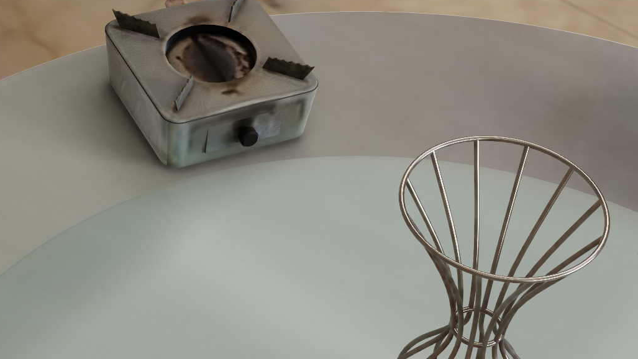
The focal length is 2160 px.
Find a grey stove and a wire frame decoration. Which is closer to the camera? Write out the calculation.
Grey stove: pixel (229, 89), depth ~ 217.5 cm
Wire frame decoration: pixel (538, 281), depth ~ 150.5 cm
Comparison: 150.5 < 217.5
Answer: wire frame decoration
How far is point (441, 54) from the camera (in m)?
2.370
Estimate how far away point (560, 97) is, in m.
2.330
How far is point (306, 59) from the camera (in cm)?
234.2
